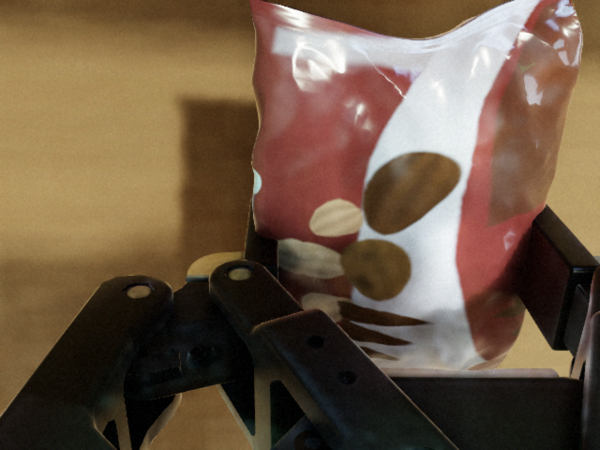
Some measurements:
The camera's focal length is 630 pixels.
**Question:** Which would the camera see as farther away: pixel column 454, row 413 or pixel column 161, row 404?
**Answer:** Pixel column 161, row 404

**Question:** Which would the camera see as farther away: pixel column 254, row 352 or pixel column 488, row 90?
**Answer:** Pixel column 488, row 90

**Question:** Which would the camera see as farther away: pixel column 437, row 407 or pixel column 312, row 247?
**Answer:** Pixel column 312, row 247

**Question:** is the camera less than 8.3 centimetres away from pixel column 291, row 194
Yes or no?
**Answer:** No

**Question:** How far off is pixel column 254, row 352 from pixel column 291, row 194?
**Answer:** ~4.1 centimetres

